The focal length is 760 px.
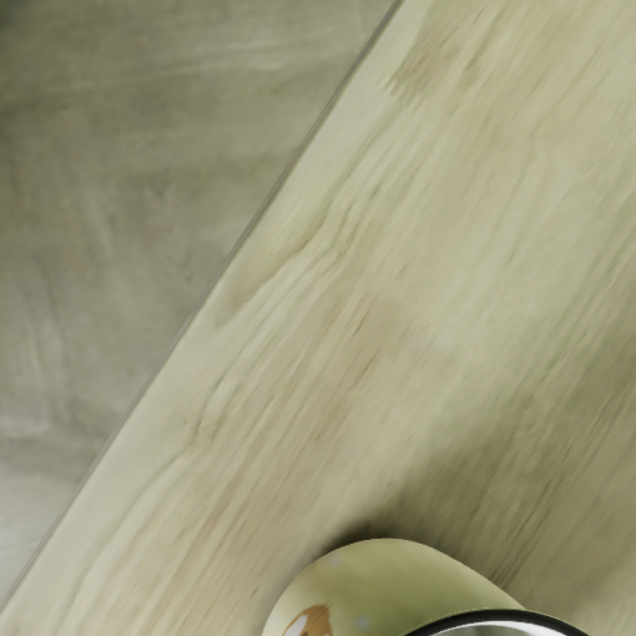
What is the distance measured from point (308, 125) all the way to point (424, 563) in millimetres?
808

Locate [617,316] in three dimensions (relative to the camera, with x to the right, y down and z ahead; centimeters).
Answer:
(11.1, -0.1, 28.6)

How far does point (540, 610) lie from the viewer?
27.9 centimetres

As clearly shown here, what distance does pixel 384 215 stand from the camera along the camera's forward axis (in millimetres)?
264

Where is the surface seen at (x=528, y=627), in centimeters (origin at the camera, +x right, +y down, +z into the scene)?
(5.2, 7.6, 18.7)

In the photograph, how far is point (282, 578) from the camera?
0.256 metres

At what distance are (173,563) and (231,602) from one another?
0.079 feet

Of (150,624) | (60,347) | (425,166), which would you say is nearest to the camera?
(150,624)

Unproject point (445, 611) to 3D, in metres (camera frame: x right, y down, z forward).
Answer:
(0.032, 0.075, 0.193)

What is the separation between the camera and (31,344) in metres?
0.890

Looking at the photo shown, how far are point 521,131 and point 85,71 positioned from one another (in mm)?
752

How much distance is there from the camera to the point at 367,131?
26.2cm

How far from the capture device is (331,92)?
0.975 m

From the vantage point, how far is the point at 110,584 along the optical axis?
24.2 cm

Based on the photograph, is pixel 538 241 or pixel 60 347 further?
pixel 60 347

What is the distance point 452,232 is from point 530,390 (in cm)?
6.4

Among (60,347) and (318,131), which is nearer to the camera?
(318,131)

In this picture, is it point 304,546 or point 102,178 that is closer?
point 304,546

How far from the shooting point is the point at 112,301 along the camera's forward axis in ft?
2.991

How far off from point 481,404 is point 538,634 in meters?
0.096

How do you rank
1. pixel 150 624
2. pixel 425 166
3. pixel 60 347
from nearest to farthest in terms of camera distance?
pixel 150 624
pixel 425 166
pixel 60 347

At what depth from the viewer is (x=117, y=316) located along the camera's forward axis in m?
0.913

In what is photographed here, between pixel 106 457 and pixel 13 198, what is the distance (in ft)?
2.388
